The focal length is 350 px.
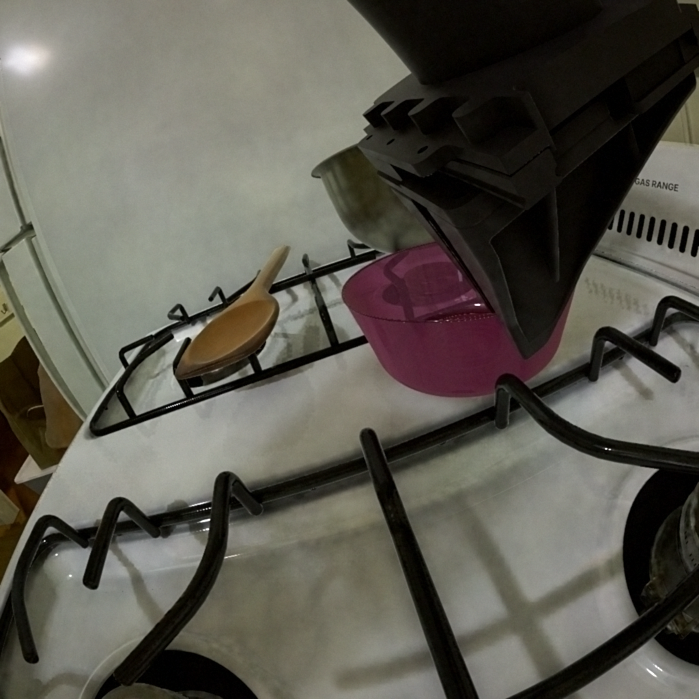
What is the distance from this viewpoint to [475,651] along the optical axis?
8.2 cm

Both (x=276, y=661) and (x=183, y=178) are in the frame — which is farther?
(x=183, y=178)

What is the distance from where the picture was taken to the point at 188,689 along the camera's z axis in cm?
11.6

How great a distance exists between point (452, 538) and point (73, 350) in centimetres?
61.7

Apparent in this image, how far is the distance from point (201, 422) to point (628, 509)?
23.4cm

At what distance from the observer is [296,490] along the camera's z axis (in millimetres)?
143

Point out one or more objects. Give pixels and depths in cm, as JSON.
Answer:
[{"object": "wooden spoon", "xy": [240, 341], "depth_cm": 21.8}, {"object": "burner grate", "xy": [435, 618], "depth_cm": 6.4}, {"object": "fridge door", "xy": [39, 310], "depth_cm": 42.5}]

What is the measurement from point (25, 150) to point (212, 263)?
0.39 m

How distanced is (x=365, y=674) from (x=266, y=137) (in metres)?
0.54

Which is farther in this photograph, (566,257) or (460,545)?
(460,545)

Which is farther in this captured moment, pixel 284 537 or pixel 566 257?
pixel 284 537

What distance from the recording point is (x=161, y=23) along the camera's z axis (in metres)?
0.30

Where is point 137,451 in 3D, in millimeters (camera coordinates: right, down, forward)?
(-140, 67, 197)

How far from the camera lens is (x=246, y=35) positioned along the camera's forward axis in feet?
1.11

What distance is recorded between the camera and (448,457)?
14.8 cm

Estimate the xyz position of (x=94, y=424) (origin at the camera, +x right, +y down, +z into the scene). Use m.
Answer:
(-0.224, 0.066, 0.249)

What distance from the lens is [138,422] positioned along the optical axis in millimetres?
236

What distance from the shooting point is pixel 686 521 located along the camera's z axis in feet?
0.25
